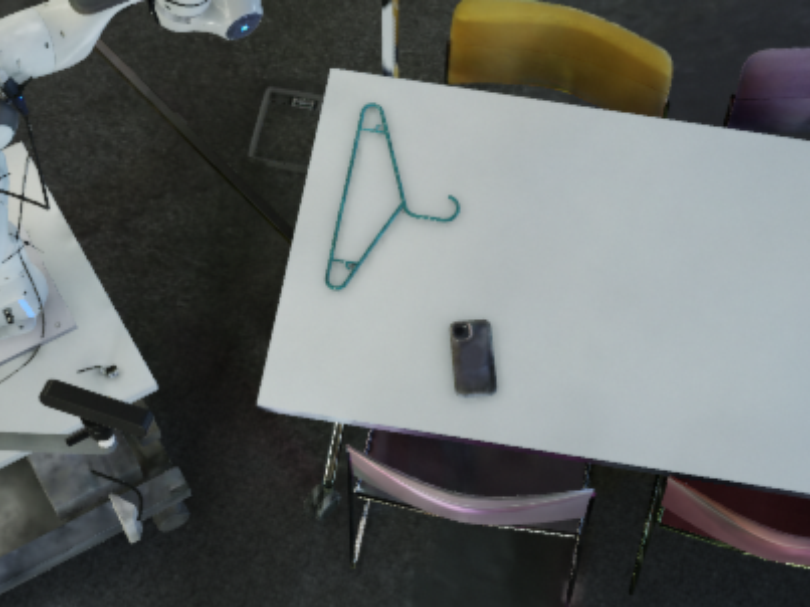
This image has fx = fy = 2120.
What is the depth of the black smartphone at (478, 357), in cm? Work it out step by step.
Real size ~ 7.9 cm
Endpoints: (452, 360), (494, 356)
Size in the image = sqrt((494 - 452)**2 + (360 - 356)**2) = 42 px
Distance = focal length * real size / size in the image = 2120 * 7.9 / 42 = 398.8 cm
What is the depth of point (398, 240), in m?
4.136
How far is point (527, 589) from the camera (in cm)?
461.3
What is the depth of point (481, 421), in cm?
398.2
